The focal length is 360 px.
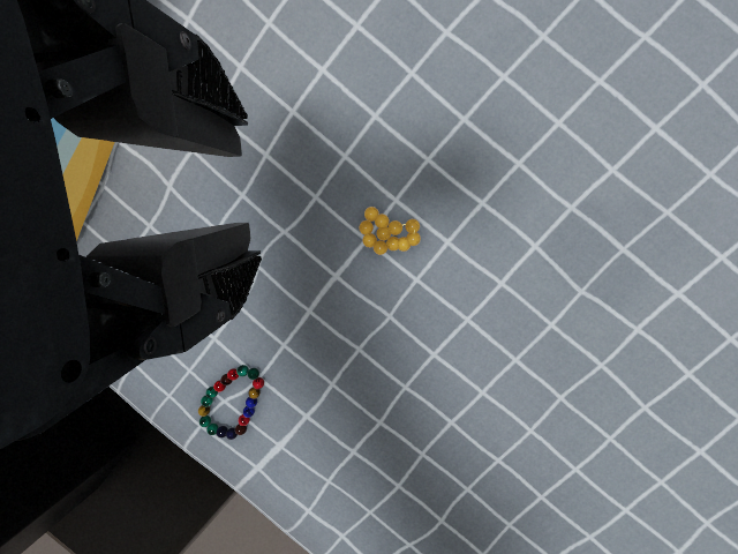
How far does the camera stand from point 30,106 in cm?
6.1

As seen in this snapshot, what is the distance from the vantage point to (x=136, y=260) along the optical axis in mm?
112

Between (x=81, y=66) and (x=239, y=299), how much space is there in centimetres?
9.9

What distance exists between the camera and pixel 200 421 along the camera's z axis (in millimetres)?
314

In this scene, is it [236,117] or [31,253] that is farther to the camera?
[236,117]

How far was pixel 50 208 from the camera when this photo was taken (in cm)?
6.4

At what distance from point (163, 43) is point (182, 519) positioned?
847mm

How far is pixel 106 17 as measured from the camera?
9.2 cm

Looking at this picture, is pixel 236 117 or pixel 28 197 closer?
pixel 28 197

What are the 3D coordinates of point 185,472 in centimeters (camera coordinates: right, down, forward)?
(-34.9, 37.0, 67.6)

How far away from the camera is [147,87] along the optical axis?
10.4 centimetres

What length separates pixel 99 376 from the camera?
9.6 centimetres

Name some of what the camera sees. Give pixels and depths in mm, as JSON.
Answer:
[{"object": "multicolour bead bracelet", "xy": [211, 431], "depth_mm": 314}, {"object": "yellow bead bracelet", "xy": [371, 212], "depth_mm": 271}]

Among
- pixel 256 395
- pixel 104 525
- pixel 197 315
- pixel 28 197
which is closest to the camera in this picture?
pixel 28 197

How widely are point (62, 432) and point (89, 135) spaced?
704 mm

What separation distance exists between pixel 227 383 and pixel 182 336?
20.7 cm

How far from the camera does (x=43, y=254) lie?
0.063 meters

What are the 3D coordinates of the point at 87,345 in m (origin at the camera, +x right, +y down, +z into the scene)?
(-0.057, 0.014, 0.072)
